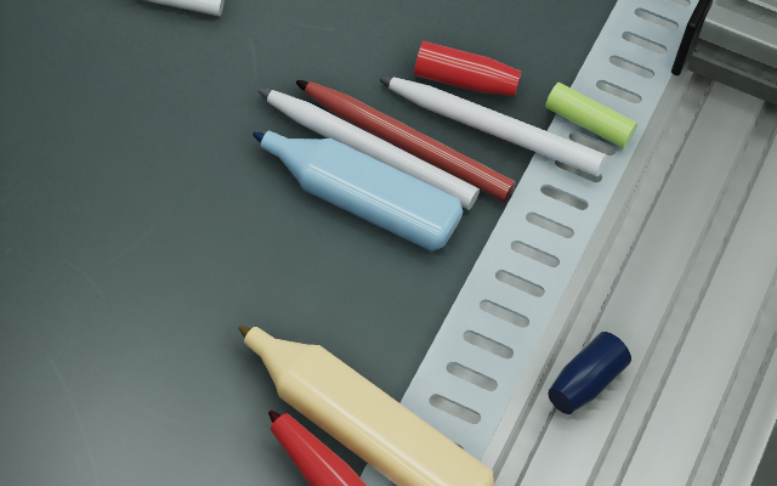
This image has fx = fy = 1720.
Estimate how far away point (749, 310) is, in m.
0.615
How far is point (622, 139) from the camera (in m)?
0.644
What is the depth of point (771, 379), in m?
0.600
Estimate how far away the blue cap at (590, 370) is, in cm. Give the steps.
Physical span ≈ 3.2 cm
Edges: (555, 406), (621, 340)
Span in the image = √((621 - 555)² + (406 - 340)²) = 93 px
Distance from the camera = focal length · physical span / span in the image = 1720 · 3.2 / 93 = 59.2 cm
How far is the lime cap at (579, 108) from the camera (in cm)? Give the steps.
Physical span ≈ 3.5 cm
Edges: (550, 93), (632, 136)
Span in the image = √((632 - 550)² + (136 - 93)²) = 93 px
Distance from the camera = focal length · physical span / span in the image = 1720 · 3.5 / 93 = 64.7 cm
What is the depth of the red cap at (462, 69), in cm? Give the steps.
Physical span ≈ 4.0 cm
Edges: (417, 58), (518, 83)
Span in the image = √((518 - 417)² + (83 - 58)²) = 104 px
Distance from the camera = focal length · physical span / span in the image = 1720 · 4.0 / 104 = 66.2 cm
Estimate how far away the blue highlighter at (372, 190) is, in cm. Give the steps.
Physical span ≈ 8.4 cm
Edges: (252, 133), (454, 229)
Span in the image = √((454 - 252)² + (229 - 133)²) = 224 px
Distance from the camera = focal length · physical span / span in the image = 1720 · 8.4 / 224 = 64.5 cm
